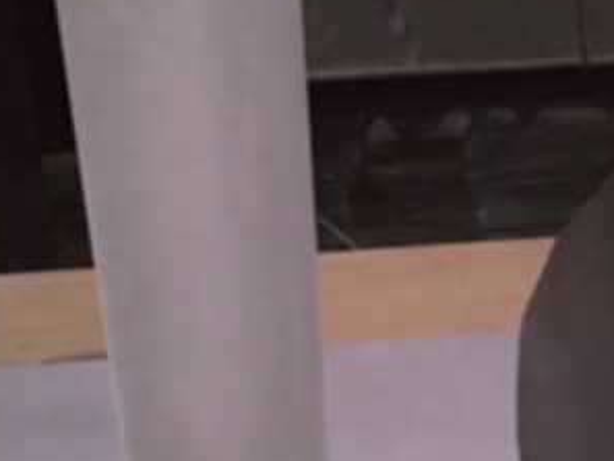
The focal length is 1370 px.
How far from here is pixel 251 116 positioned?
0.383ft

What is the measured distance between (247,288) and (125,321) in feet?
0.041

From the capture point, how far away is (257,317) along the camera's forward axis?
0.126 meters

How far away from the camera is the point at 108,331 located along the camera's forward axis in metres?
0.132

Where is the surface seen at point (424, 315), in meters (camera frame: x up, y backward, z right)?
(-0.030, -0.489, 0.042)

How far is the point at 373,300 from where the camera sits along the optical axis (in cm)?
50.0

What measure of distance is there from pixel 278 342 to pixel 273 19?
0.102ft

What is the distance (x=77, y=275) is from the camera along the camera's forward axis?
0.530m

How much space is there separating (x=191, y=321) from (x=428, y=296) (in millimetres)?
380

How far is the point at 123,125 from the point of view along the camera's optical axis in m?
0.116

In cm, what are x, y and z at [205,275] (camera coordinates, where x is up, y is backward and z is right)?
(-0.4, -12.2, -0.9)

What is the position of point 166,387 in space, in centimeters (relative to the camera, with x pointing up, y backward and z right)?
(-1.5, -12.9, -1.3)

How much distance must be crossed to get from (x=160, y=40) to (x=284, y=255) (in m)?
0.024

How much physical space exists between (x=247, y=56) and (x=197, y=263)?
0.064 feet

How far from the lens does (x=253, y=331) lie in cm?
12.6

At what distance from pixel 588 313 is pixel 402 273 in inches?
17.41

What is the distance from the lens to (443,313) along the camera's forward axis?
1.606ft

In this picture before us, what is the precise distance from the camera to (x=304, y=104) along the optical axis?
0.406 ft
